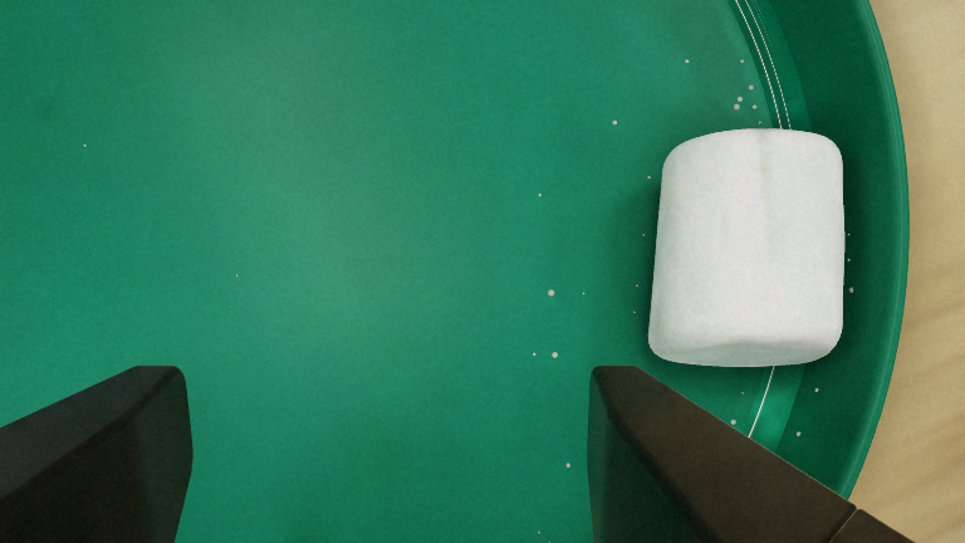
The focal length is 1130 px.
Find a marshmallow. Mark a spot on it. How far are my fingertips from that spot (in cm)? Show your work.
Where the fingertips would meet: pixel (389, 422), depth ≈ 10.3 cm
Marshmallow: pixel (750, 187), depth ≈ 15.1 cm
Ahead = object depth − fingertip depth = 15.1 − 10.3 = 4.8 cm
Right of the fingertips ≈ 4.4 cm
Down from the fingertips ≈ -2.5 cm
Distance = √(ahead² + right² + down²) = √(4.8² + 4.4² + (-2.5)²) = 7.0 cm
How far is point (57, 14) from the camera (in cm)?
17.3
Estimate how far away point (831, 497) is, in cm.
6.9
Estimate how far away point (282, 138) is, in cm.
17.3
